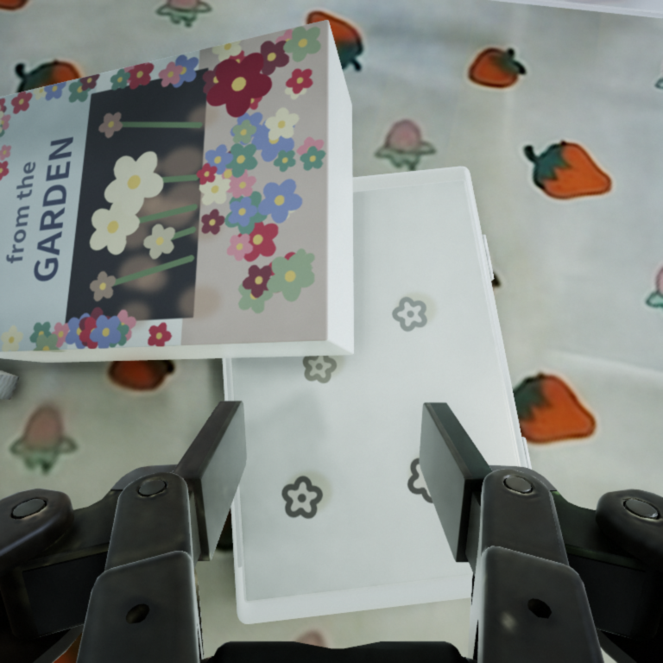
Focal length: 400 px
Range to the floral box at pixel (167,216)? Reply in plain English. The camera sees the floral box at pixel (167,216) at a depth of 5.9 in.
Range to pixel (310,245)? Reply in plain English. The camera sees pixel (310,245) at a depth of 5.3 in.
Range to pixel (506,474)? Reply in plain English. The camera sees pixel (506,474) at a depth of 3.0 in.
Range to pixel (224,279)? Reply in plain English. The camera sees pixel (224,279) at a depth of 5.5 in.
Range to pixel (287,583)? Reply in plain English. The camera sees pixel (287,583) at a depth of 6.6 in.
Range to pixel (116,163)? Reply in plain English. The camera sees pixel (116,163) at a depth of 6.3 in.
